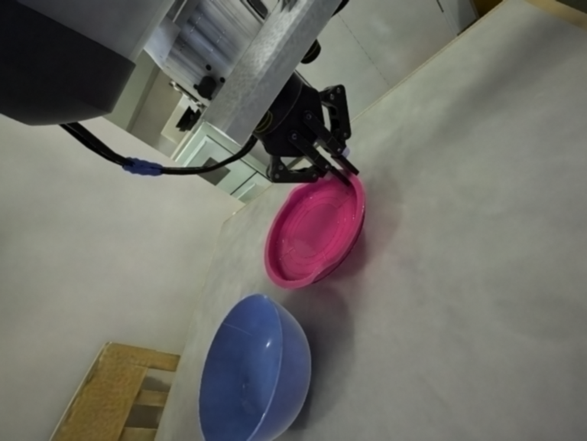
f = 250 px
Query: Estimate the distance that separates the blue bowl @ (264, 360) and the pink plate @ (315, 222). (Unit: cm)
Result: 19.7
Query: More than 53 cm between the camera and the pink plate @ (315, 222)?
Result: no
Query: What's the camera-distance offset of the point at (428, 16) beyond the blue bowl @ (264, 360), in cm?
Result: 103.3
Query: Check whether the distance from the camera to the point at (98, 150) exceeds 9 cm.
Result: yes
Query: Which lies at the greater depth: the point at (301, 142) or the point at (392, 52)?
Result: point at (392, 52)
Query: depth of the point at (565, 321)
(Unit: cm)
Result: 16.1
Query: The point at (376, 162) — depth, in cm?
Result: 37.3
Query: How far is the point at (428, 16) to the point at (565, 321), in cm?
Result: 177.4
